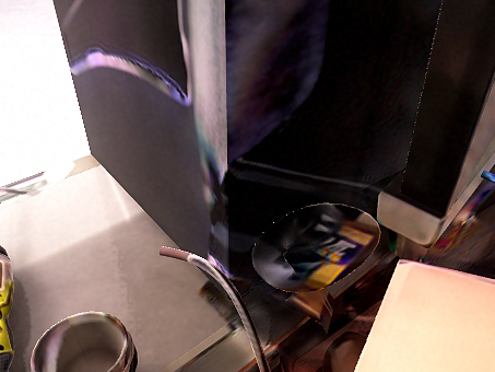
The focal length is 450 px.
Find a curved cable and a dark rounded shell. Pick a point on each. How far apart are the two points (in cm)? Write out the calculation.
Curved cable: pixel (250, 333), depth ≈ 48.6 cm
Dark rounded shell: pixel (329, 229), depth ≈ 52.6 cm
Gap across the image ≈ 14.3 cm
Depth gap = 52.6 - 48.6 = 4.0 cm
Distance = √(gap across the image² + depth gap²) = √(14.3² + 4.0²) = 14.8 cm
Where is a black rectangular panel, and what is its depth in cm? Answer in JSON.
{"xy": [479, 102], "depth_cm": 44.4}
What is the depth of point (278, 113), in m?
0.43
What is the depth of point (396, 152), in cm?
66.2
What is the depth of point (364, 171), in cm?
62.2
